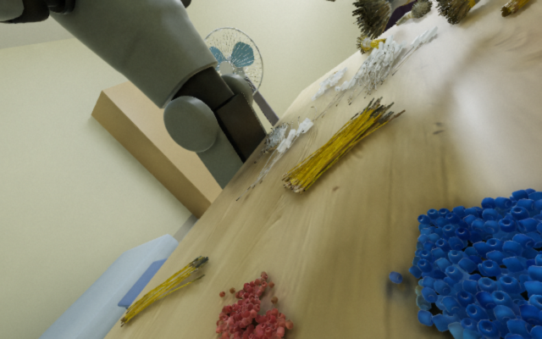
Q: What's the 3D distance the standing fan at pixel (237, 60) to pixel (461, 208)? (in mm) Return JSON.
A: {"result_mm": 1481}
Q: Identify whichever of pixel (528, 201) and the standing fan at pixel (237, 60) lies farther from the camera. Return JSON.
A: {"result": "standing fan at pixel (237, 60)"}
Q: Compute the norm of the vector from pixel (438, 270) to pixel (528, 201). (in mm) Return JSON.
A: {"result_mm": 43}
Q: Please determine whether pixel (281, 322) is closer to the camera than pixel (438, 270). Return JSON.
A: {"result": false}
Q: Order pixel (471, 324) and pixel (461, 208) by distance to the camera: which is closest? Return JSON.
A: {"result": "pixel (471, 324)"}
